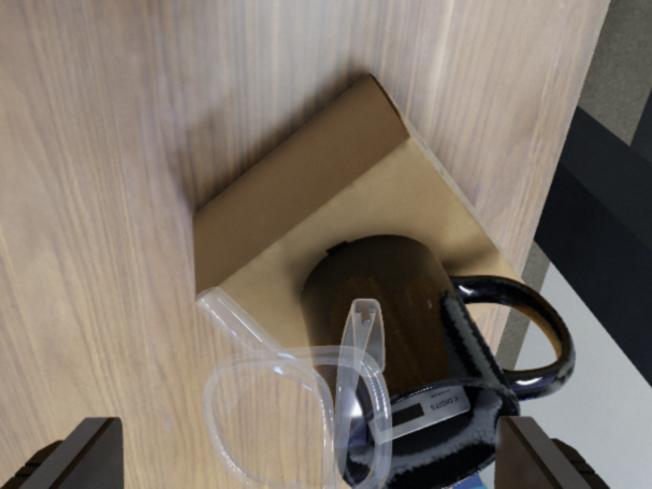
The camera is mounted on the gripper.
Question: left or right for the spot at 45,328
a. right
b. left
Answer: b

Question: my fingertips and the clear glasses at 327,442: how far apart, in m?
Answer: 0.008 m

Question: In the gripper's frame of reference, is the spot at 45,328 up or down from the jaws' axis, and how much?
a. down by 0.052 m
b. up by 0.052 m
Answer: a

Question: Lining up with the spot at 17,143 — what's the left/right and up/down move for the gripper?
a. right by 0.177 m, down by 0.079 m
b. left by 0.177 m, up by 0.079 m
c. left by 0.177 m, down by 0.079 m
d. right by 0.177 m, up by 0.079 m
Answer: b

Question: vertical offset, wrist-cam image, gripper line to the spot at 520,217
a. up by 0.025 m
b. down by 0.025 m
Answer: a

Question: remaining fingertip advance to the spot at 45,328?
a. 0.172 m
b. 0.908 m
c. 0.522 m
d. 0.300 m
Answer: d

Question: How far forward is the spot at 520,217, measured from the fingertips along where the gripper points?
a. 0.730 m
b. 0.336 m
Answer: b

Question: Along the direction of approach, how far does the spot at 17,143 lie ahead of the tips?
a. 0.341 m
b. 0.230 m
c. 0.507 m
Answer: b

